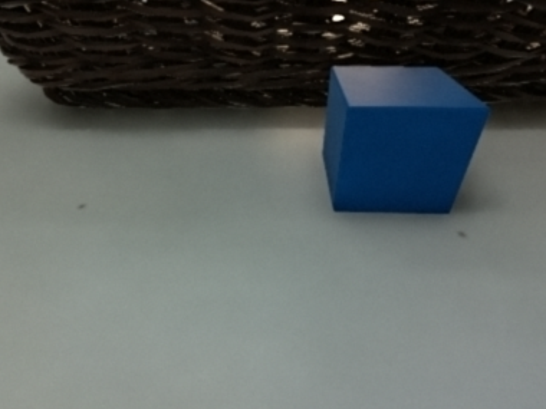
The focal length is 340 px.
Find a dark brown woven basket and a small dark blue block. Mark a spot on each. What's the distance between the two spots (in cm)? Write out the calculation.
Dark brown woven basket: pixel (247, 20), depth ≈ 11.0 cm
Small dark blue block: pixel (410, 162), depth ≈ 7.7 cm
Offset in the image plane ≈ 6.1 cm
Depth offset = 11.0 − 7.7 = 3.3 cm
Straight-line distance = √(offset in the image plane² + depth offset²) = √(6.1² + 3.3²) = 6.9 cm
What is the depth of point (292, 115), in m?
0.136
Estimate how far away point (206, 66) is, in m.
0.129
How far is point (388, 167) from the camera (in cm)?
7.8
